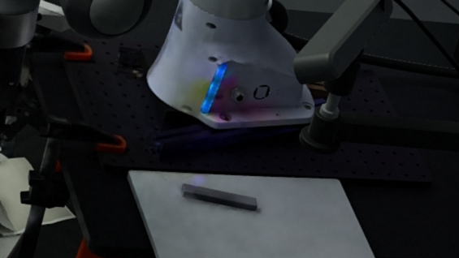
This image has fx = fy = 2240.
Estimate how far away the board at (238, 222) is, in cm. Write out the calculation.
Real size ~ 29.3 cm
Edges: (139, 210), (366, 238)
Apparent size = sqrt((366 - 139)**2 + (238 - 210)**2) = 229 px
Distance = focal length * real size / apparent size = 2240 * 29.3 / 229 = 286.6 cm
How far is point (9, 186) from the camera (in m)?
2.964
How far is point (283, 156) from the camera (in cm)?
292.5
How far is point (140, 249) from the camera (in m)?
2.698
